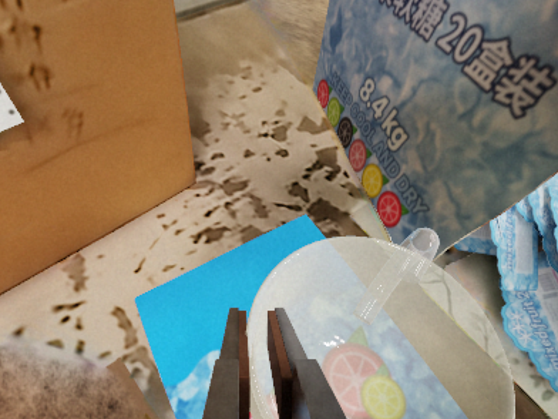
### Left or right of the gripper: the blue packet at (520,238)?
right

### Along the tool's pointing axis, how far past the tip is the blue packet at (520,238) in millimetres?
240 mm

